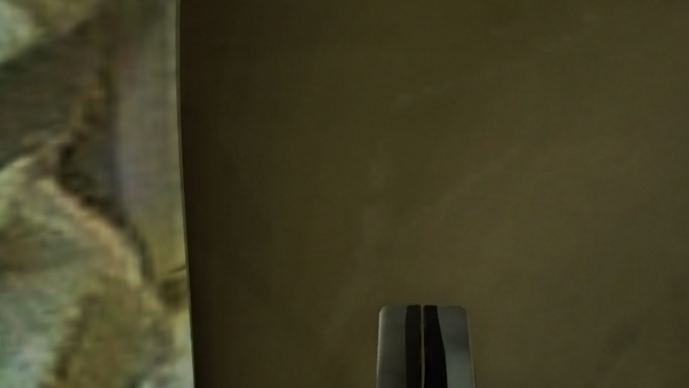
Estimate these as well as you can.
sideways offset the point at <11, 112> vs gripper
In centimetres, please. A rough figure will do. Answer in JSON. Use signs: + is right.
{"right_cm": -8}
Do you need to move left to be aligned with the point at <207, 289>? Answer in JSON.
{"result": true}
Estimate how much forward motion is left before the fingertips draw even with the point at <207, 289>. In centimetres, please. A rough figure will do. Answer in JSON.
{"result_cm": 6}
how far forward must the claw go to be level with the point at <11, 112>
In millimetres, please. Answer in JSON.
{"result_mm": 36}
